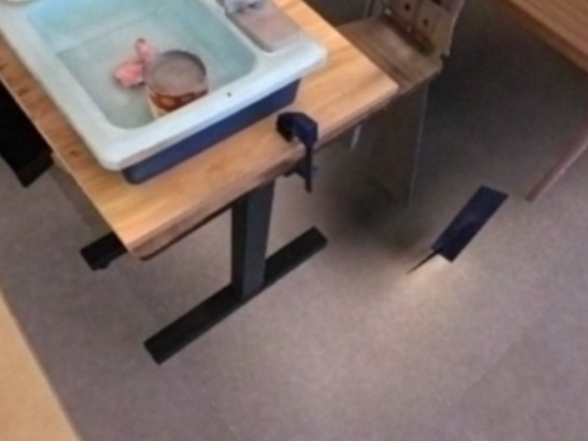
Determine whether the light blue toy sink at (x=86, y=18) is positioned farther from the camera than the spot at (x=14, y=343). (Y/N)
Y

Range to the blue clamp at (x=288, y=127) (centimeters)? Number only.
58.9

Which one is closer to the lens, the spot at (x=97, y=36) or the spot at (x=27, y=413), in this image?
spot at (x=27, y=413)

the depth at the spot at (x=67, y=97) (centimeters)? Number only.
50.1

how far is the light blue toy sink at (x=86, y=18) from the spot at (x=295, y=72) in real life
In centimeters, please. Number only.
25.6

